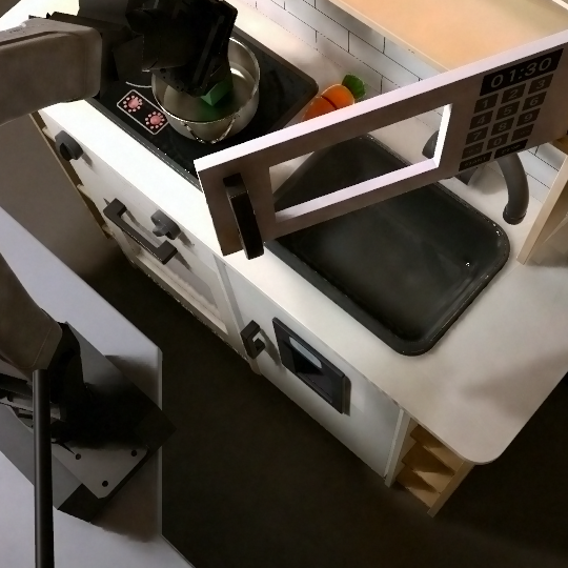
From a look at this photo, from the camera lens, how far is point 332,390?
102.8 centimetres

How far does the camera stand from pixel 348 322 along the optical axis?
861 mm

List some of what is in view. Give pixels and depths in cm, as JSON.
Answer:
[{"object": "tap spout", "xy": [520, 198], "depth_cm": 78.7}, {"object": "microwave door", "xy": [297, 198], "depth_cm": 58.7}]

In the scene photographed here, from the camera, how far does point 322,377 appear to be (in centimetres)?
110.8

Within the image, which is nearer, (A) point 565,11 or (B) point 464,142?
(B) point 464,142

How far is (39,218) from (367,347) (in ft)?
3.044

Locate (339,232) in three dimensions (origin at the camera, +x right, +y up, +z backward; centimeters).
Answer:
(6.4, 5.9, -96.7)

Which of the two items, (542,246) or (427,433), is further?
(427,433)

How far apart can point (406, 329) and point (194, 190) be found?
0.931 feet

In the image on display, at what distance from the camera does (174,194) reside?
934 mm

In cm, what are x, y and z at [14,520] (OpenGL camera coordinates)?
(-30.2, -26.5, -92.1)

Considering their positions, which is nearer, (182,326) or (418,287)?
(418,287)

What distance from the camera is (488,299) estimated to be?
0.860 metres

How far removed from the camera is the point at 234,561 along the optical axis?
1307 millimetres

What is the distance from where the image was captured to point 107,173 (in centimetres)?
104.3

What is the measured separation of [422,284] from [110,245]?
77.2 cm

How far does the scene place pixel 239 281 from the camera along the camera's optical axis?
0.971m

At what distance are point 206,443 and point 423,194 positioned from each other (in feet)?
2.132
